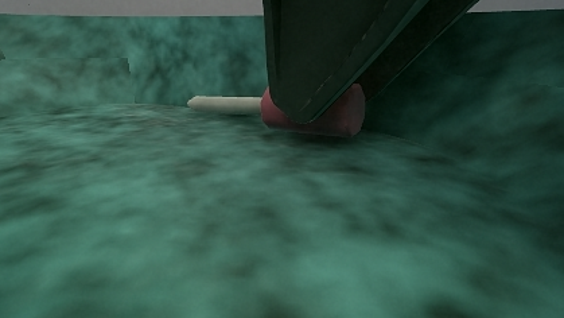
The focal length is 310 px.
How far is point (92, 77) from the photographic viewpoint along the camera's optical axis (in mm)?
136

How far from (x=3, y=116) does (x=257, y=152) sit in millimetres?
101

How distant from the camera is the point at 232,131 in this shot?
0.328 feet

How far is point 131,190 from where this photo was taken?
61mm

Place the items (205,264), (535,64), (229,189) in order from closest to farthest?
(205,264) → (229,189) → (535,64)

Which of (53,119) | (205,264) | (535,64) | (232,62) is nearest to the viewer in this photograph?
(205,264)

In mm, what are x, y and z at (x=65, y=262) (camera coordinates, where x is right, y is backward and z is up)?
(-30, -41, -14)

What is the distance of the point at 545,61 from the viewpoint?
0.09m

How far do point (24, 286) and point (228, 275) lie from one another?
0.084 feet

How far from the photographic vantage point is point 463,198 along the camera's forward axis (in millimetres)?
63

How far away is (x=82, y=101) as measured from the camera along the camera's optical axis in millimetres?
129

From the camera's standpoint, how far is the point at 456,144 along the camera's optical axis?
8.7 centimetres

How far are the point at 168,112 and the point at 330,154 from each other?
0.07 meters

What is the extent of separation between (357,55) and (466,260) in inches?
1.62

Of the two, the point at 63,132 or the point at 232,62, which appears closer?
the point at 63,132

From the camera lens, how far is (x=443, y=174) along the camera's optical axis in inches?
2.91

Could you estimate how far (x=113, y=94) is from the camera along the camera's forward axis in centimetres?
13.4

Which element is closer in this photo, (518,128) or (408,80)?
(518,128)

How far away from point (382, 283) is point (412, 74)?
86 mm

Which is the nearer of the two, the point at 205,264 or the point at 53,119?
the point at 205,264

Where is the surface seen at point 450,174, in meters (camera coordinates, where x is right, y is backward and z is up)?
(0.038, -0.074, -0.004)

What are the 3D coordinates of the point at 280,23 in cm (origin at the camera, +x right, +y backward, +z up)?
(0.0, -7.4, 3.2)

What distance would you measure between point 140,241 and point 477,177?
0.07 m
